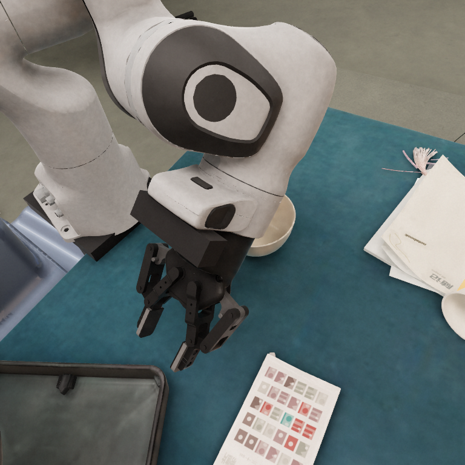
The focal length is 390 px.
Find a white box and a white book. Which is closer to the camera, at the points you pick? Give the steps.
White box: at (299, 407), depth ≈ 45.6 cm
White book: at (433, 257), depth ≈ 56.1 cm
Depths: 45.6 < 56.1
Closer: white box
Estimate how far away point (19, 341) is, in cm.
56.0
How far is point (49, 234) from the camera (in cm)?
114.0
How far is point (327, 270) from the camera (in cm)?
58.1
